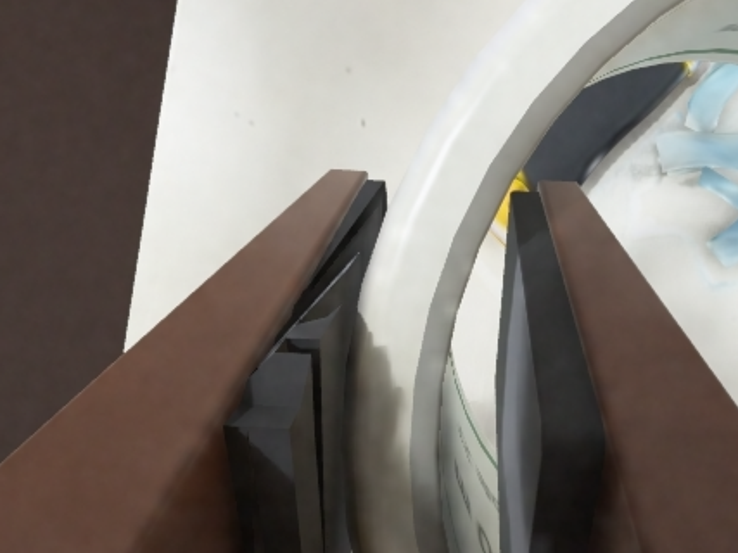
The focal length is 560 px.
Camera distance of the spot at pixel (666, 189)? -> 24.8 centimeters.
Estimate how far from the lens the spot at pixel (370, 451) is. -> 4.1 centimeters.
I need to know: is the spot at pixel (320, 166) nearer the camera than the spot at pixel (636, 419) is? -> No.
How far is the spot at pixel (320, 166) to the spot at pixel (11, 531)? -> 25.1 centimeters.
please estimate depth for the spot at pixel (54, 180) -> 102.4 centimeters.
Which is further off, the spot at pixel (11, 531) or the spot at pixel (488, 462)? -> The spot at pixel (488, 462).
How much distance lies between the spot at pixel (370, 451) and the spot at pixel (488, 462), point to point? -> 4.5 centimeters.
